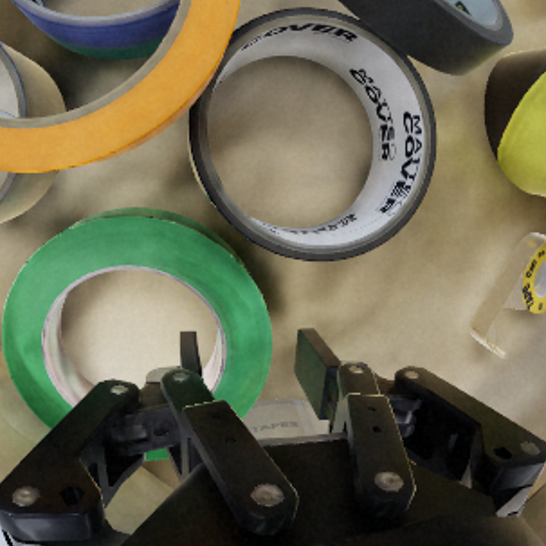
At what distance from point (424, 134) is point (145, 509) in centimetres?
21.2

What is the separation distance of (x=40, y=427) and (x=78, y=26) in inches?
6.65

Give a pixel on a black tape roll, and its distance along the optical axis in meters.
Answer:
(373, 62), 0.138 meters

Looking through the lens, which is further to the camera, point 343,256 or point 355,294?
point 355,294

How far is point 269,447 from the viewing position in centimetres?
9.3

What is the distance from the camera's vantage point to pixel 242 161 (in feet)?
0.569

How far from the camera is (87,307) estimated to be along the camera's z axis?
0.175 metres

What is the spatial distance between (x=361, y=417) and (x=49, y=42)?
0.606ft

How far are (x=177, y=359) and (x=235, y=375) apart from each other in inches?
1.42

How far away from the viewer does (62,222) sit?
0.163 metres

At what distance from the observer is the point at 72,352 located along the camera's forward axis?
7.05 inches

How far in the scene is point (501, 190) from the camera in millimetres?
205

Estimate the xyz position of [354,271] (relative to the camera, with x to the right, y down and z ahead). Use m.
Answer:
(0.040, -0.001, 0.198)

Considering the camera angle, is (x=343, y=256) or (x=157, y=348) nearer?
(x=343, y=256)

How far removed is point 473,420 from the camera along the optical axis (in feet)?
0.337

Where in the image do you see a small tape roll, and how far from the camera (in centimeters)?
(539,254), 20.5 centimeters

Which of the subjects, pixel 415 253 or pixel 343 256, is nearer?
pixel 343 256

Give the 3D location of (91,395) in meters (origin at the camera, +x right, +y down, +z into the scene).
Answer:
(-0.050, 0.034, 0.101)

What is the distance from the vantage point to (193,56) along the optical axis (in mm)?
92

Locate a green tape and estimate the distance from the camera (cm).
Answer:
[36, 364], 15.2 cm
